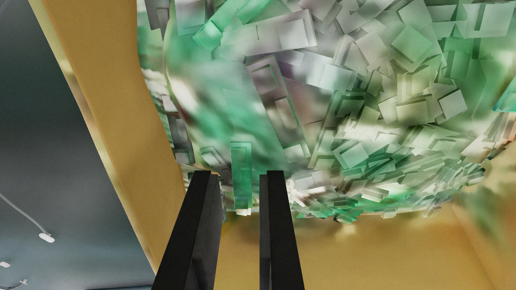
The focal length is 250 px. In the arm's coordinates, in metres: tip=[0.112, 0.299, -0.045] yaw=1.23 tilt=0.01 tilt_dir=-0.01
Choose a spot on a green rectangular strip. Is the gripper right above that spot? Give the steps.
Green rectangular strip: pixel (238, 164)
Going straight down, the gripper lands at: (241, 183)
Gap right in the picture ≈ -0.001 m
Gap up in the picture ≈ 0.011 m
Picture right, in the arm's axes = (cos(yaw), sin(yaw)) = (cos(1.23), sin(1.23)) = (0.334, 0.942)
Picture up, in the arm's axes = (-sin(yaw), cos(yaw)) = (-0.942, 0.334)
Move = gap right * picture right + gap up * picture up = -0.001 * (0.334, 0.942) + 0.011 * (-0.942, 0.334) = (-0.011, 0.003) m
New position = tip + move = (0.112, 0.299) + (-0.011, 0.003) = (0.101, 0.302) m
Distance to move = sqrt((-0.011)^2 + 0.003^2) = 0.011 m
Lined up (within 0.02 m)? 0.011 < 0.02, so yes
